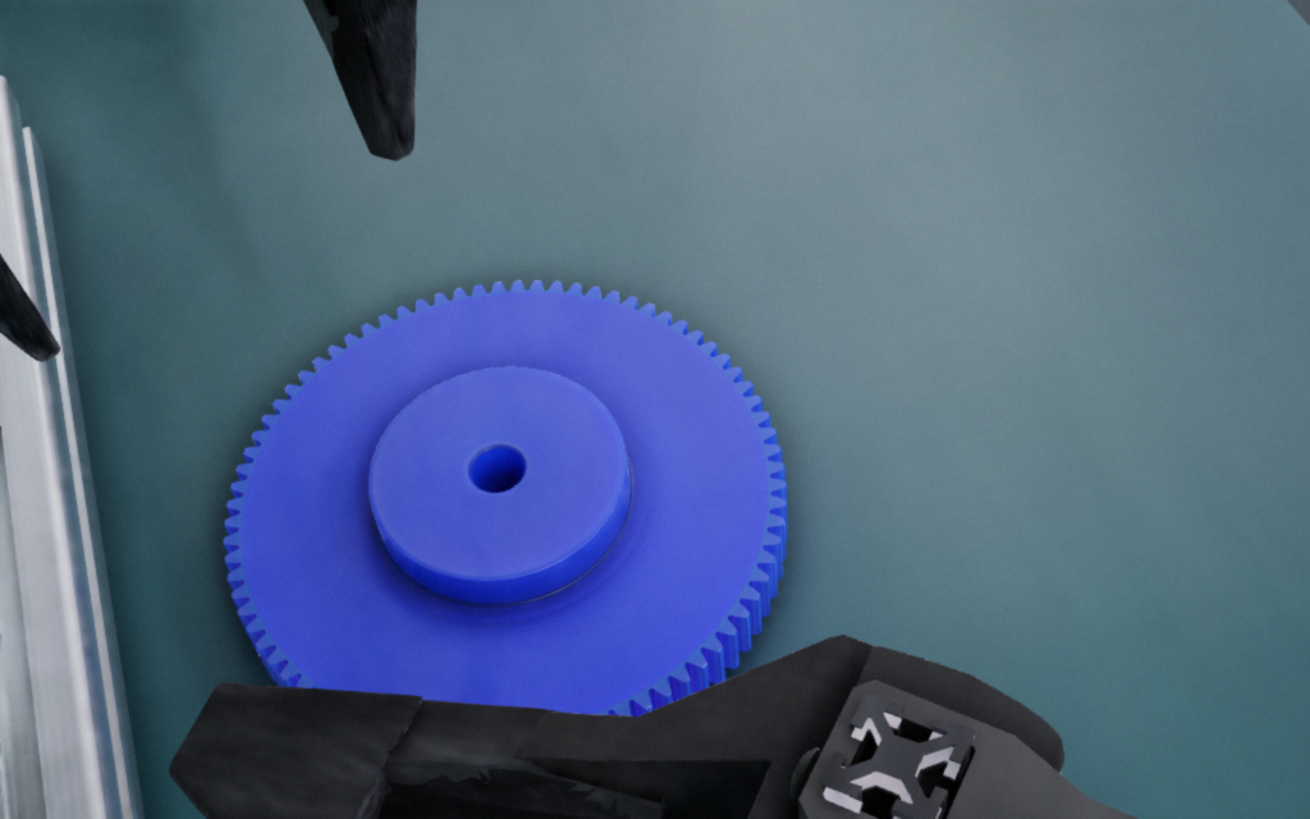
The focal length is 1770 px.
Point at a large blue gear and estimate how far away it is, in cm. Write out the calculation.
Pixel: (607, 518)
Edge pixels: (236, 467), (786, 517)
Apparent size = sqrt((786 - 236)^2 + (517 - 467)^2) = 552 px
Physical size: about 12.3 cm
Distance from the camera = focal length * physical size / apparent size = 1770 * 12.3 / 552 = 39.4 cm
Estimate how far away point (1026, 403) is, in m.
0.409
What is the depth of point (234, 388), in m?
0.428
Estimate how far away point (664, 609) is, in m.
0.365
